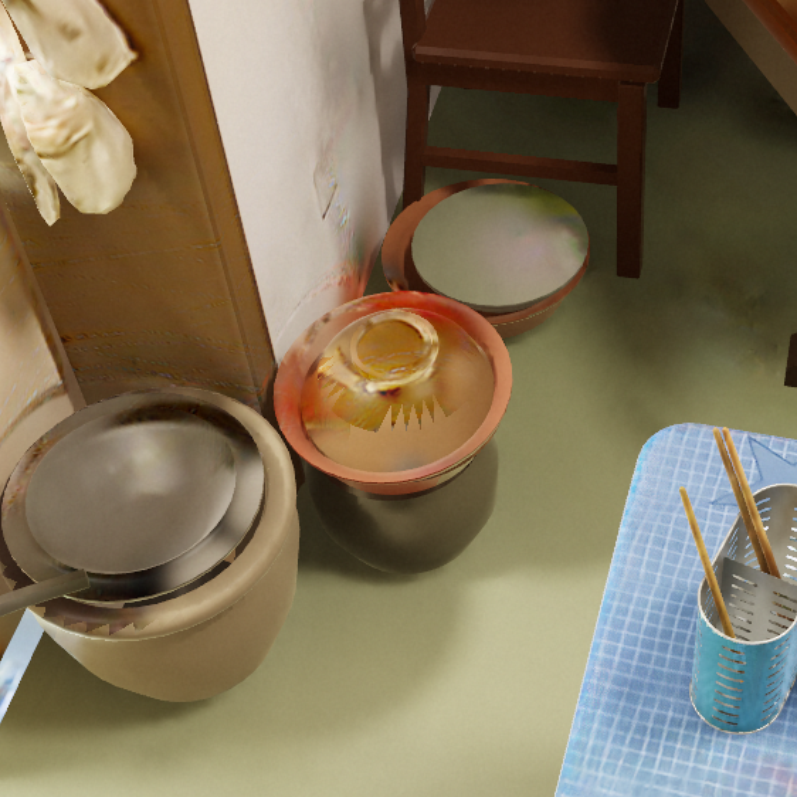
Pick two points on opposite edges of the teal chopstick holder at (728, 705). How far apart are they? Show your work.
Real span ≈ 20.6 cm
Opposite edges: (732, 734), (785, 483)
Span in the image = √((785 - 732)² + (734 - 483)²) = 257 px
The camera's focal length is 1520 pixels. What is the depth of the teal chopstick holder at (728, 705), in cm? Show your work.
Depth = focal length × real span / span in the image = 1520 × 20.6 / 257 = 121.8 cm
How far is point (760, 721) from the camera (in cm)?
122.4
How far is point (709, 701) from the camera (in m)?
1.214
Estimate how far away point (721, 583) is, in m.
1.228
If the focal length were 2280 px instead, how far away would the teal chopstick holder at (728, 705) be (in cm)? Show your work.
Depth = focal length × real span / span in the image = 2280 × 20.6 / 257 = 182.8 cm
